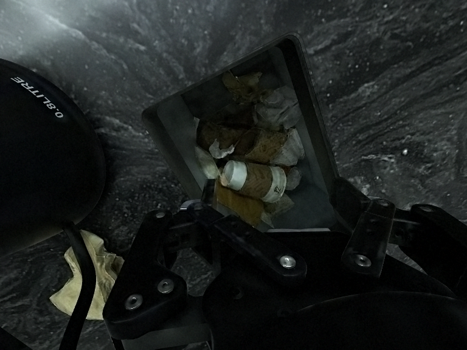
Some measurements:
what sideways move puts the gripper in line with pixel x=238, y=117?

left 17 mm

To reach pixel x=191, y=98, how far do I go left or right, up or down, forward or back?

left 122 mm, up 43 mm, forward 365 mm

lateral delta fingertips to pixel x=63, y=51

left 161 mm

Along the direction of approach, how far does pixel x=63, y=51 lie ahead of the tips?

~33 mm

how far forward must the claw go to be level with pixel x=238, y=117

~287 mm

